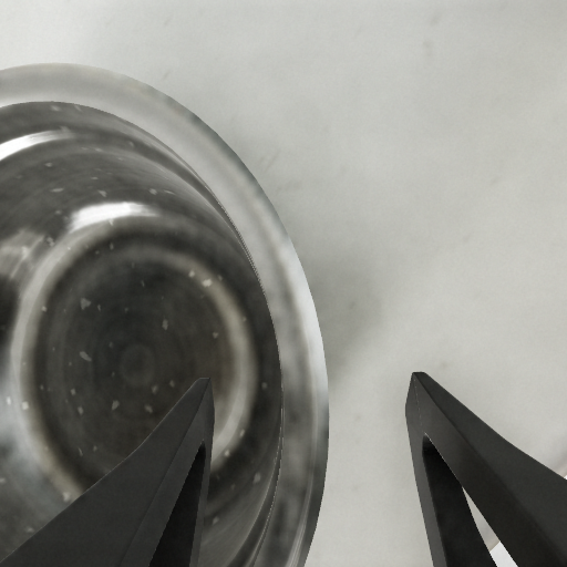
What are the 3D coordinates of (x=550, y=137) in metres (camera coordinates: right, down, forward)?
(0.079, -0.043, 0.139)

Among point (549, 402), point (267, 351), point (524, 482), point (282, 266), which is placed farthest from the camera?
point (267, 351)

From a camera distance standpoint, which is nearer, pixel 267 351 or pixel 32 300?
pixel 267 351

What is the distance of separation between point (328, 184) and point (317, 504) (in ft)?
0.335

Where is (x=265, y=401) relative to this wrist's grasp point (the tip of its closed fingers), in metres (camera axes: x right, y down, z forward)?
(-0.013, 0.013, 0.043)

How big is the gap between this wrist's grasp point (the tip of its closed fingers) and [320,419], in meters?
0.023

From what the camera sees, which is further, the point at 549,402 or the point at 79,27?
the point at 79,27

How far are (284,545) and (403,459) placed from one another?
64 millimetres

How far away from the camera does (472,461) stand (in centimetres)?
8.0

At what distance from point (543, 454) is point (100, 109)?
0.508 ft

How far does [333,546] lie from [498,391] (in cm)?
7.4

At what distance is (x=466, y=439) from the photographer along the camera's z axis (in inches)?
3.26

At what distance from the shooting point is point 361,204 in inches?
6.17

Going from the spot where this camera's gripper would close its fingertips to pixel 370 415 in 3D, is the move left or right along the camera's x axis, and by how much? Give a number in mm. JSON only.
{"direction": "right", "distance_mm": 22}

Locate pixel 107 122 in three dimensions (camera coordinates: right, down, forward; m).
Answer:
(-0.047, -0.043, 0.126)

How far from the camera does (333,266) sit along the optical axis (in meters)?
0.159

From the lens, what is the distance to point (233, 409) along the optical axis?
0.546 ft

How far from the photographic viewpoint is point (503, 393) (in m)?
0.141

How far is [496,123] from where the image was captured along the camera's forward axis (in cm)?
14.4

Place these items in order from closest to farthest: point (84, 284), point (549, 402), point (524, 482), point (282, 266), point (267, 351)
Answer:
point (524, 482) → point (282, 266) → point (549, 402) → point (267, 351) → point (84, 284)

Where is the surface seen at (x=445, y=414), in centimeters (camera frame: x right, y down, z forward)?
(3.2, 2.6, 9.2)

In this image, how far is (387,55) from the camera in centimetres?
15.6

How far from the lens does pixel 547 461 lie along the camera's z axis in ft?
0.447

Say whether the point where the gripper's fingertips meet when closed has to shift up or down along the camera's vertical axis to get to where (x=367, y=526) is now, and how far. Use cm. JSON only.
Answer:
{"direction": "down", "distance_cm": 5.1}

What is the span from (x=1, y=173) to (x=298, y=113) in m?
0.101

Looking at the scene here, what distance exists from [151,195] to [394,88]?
9.2 centimetres
